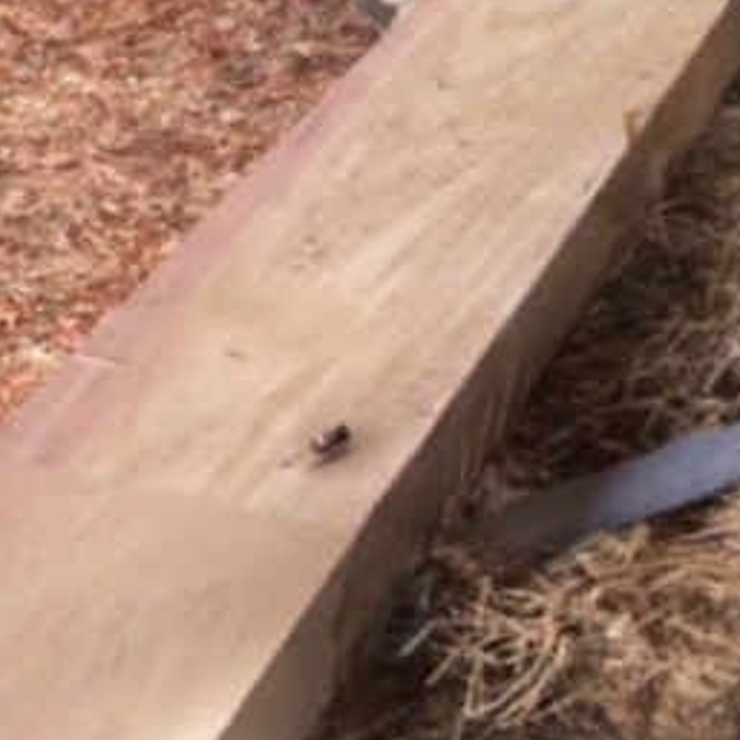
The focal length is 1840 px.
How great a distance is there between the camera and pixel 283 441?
2.631 feet

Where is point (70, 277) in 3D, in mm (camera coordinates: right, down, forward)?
(-397, -123, 2433)

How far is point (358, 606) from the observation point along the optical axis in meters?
0.768

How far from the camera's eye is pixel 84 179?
8.615 feet

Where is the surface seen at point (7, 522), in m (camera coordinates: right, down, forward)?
(-0.152, 0.064, 0.776)

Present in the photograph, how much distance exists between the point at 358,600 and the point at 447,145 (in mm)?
312

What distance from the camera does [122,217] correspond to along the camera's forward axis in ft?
8.332

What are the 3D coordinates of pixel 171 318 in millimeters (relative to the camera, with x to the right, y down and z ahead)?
(-95, -25, 883)

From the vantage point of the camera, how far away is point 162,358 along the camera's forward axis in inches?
33.77

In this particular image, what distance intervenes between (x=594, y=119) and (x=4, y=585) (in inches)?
16.90

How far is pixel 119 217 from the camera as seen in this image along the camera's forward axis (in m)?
2.540

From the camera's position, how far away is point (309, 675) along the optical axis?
737 mm

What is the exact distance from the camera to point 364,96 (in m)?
1.036

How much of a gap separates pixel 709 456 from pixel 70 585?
12.32 inches

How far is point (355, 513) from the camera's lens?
0.761 meters
